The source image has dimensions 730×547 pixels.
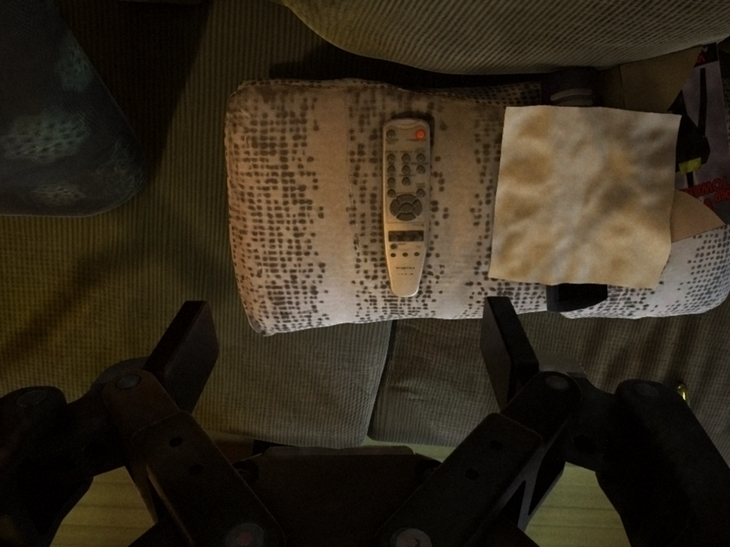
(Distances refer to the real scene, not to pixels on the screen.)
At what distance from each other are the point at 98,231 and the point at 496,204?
49.4 cm

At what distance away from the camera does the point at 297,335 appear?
2.316ft

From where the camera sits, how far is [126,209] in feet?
2.11

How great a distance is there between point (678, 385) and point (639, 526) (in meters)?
0.81

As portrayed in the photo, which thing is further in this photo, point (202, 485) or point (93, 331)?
point (93, 331)

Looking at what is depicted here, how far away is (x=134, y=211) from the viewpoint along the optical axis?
2.115 feet

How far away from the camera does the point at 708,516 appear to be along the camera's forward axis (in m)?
0.09

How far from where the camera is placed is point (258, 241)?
1.681 feet

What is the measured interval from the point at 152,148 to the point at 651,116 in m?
0.54

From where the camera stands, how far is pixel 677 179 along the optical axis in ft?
1.57

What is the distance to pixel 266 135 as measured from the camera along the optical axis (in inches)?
18.57

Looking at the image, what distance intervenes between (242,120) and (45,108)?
0.526 feet

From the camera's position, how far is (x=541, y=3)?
13.99 inches

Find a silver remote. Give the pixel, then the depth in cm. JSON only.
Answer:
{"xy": [398, 205], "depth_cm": 47.6}

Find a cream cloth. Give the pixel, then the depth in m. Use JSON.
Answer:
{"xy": [619, 195], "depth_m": 0.471}

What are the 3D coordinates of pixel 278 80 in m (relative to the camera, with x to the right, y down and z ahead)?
(-0.081, -0.180, 0.474)

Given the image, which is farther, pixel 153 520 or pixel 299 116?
pixel 299 116

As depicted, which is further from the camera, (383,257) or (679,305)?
(679,305)

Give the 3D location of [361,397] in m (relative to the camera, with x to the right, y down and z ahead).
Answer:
(-0.006, 0.181, 0.746)
